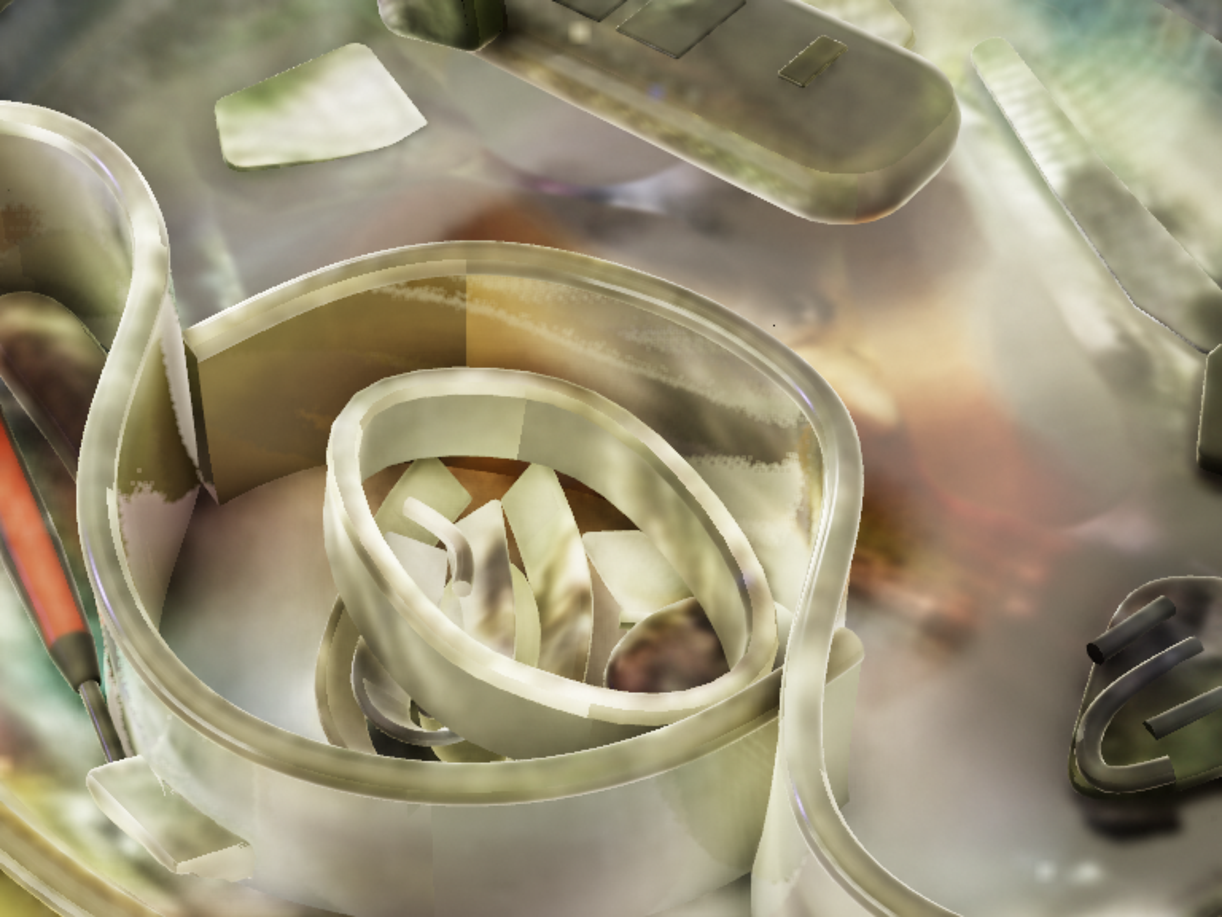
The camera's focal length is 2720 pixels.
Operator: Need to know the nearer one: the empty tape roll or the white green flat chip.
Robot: the empty tape roll
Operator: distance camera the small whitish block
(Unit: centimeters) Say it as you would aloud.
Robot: thirty-six centimetres
